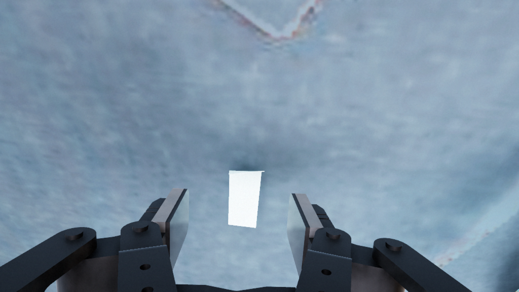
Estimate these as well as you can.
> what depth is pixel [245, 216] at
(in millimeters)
about 211 mm
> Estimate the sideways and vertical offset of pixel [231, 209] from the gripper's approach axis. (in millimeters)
left 6 mm and down 22 mm
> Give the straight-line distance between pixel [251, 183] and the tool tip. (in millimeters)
about 45 mm
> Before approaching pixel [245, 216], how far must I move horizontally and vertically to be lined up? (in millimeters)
right 3 mm and down 28 mm
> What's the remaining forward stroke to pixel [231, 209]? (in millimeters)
about 55 mm
